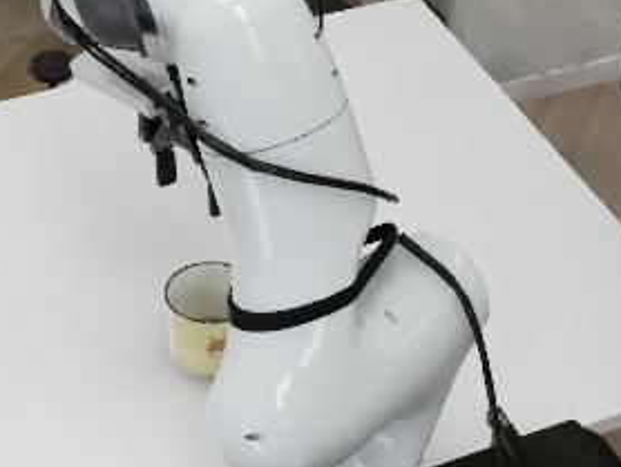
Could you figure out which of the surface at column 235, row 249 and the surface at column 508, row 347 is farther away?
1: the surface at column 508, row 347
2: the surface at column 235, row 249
1
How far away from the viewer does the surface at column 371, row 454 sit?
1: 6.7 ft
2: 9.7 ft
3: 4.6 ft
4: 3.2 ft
3
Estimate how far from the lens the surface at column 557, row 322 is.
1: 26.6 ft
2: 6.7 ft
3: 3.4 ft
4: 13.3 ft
2
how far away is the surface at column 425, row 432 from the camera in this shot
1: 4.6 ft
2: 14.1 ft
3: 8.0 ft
1
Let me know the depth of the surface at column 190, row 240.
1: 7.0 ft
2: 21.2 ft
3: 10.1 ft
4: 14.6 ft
1
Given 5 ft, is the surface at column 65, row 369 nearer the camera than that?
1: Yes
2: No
2
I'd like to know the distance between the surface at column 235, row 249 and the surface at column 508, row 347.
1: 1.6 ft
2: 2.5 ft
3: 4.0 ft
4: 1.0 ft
2
